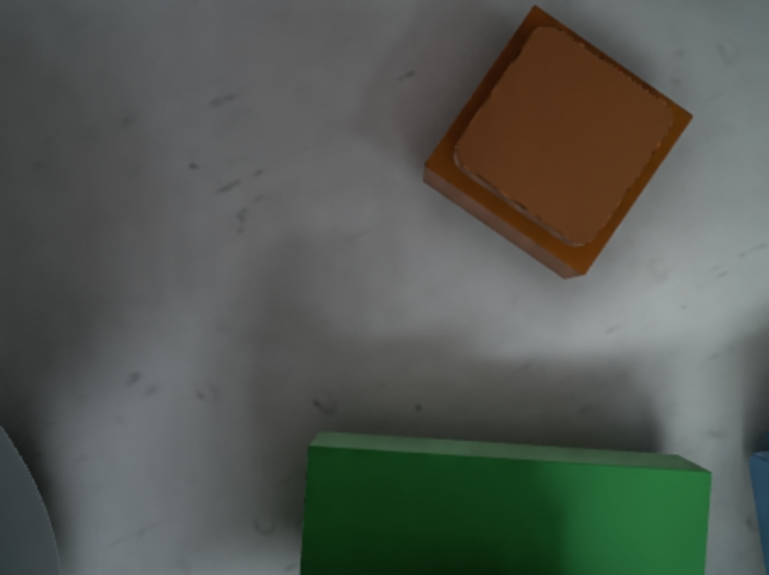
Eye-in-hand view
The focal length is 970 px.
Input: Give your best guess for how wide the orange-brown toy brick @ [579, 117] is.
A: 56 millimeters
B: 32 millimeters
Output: B: 32 millimeters
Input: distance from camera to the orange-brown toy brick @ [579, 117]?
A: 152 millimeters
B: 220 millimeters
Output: A: 152 millimeters
